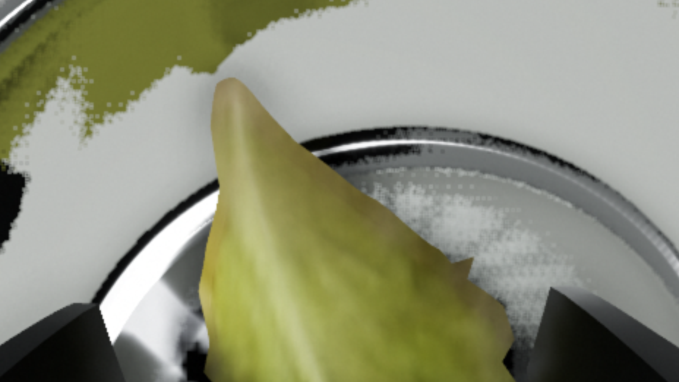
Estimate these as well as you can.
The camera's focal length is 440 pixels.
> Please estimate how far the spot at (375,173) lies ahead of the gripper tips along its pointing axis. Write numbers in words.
forty-one millimetres
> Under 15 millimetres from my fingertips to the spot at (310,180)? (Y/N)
N
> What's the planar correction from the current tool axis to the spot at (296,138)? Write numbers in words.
seven millimetres left / twenty-nine millimetres up
